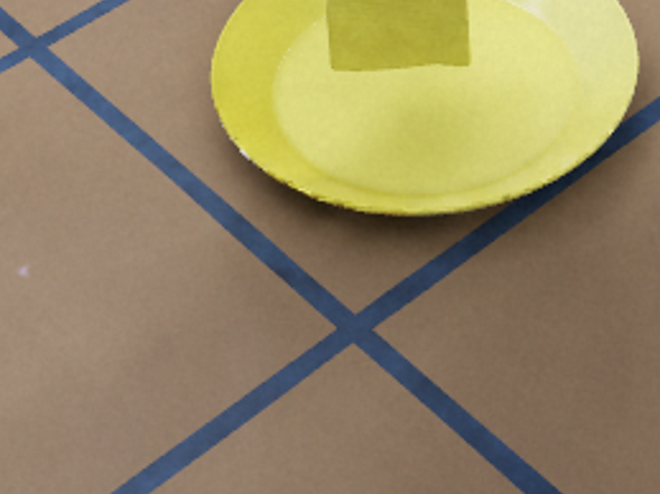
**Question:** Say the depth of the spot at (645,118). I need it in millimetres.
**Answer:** 625

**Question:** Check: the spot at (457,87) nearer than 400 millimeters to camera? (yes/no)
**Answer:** No

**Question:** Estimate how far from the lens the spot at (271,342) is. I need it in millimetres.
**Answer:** 564

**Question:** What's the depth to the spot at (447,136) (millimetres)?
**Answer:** 623

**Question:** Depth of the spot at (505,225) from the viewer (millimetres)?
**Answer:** 592

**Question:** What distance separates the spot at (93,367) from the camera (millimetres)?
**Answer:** 565

